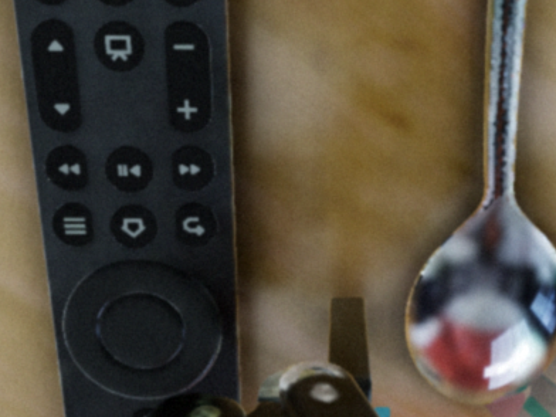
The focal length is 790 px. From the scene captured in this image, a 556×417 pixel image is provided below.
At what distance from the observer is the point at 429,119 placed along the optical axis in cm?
15.8

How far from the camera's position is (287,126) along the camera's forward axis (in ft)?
0.529

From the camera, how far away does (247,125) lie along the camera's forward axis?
0.162 m

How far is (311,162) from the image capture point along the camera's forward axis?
16.3 centimetres

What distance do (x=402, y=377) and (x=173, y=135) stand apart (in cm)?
7.6

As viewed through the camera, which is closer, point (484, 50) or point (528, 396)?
point (484, 50)

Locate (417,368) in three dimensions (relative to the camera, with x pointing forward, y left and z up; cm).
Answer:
(17.1, -3.1, -3.5)

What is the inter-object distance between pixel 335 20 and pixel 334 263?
0.051 m

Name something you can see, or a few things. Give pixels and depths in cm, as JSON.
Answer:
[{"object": "steel spoon", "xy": [504, 336], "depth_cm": 15.6}]

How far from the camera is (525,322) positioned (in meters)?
0.155

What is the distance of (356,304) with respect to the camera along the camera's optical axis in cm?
15.7

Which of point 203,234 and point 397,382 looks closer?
point 203,234

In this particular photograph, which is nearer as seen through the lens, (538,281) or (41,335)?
(538,281)

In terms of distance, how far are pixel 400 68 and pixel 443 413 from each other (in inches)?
3.12

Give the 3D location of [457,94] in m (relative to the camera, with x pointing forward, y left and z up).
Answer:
(0.156, -0.036, 0.023)

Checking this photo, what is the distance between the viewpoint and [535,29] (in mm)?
151

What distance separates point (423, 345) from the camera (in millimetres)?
164

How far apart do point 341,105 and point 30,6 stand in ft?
0.197
